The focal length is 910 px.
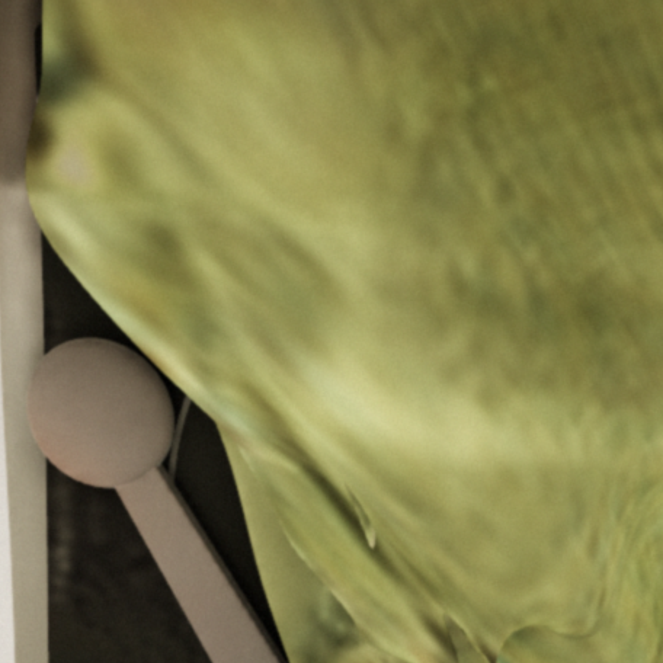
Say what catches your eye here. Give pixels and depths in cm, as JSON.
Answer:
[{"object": "grey utensil", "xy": [74, 420], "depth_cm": 15.1}]

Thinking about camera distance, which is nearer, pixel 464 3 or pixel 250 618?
pixel 464 3

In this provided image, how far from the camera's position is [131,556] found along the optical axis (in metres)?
0.16

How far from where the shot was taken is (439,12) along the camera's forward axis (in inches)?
5.15

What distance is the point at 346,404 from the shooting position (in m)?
0.14

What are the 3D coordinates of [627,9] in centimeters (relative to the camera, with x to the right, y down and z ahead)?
(4.3, -4.7, 13.3)

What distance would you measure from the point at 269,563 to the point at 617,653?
0.06 metres

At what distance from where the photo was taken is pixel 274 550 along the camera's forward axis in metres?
0.15

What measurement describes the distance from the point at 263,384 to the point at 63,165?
4.7 cm

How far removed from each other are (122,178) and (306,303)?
0.04 m

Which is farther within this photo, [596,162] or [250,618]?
[250,618]

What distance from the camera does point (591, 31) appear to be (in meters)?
0.13

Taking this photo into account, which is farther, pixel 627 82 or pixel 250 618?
pixel 250 618

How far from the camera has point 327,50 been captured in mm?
131

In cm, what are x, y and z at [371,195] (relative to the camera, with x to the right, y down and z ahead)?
(0.6, -1.9, 13.1)

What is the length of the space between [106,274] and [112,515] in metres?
0.04

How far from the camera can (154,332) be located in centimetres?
15.0

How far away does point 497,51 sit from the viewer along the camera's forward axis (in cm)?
13.3
